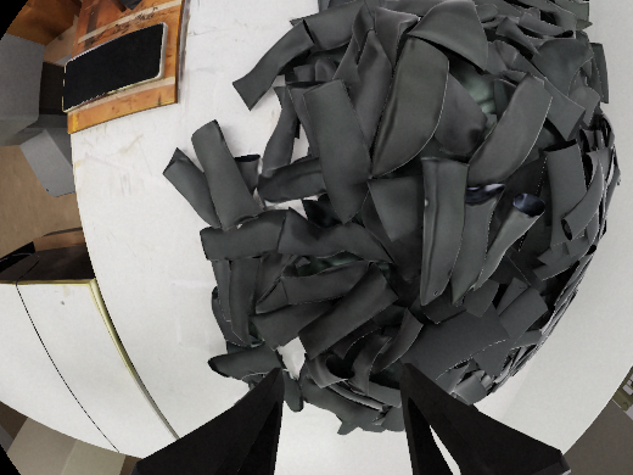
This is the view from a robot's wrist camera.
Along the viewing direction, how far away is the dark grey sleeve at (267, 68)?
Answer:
23.3 cm
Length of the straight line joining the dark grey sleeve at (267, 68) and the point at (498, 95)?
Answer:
21.3 cm
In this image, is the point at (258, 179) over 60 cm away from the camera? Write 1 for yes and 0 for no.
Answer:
0
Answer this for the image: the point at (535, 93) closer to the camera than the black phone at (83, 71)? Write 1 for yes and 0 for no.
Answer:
1
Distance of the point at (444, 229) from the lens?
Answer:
17.5 cm
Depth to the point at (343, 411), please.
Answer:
35.6 cm
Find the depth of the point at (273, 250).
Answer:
29.3 cm
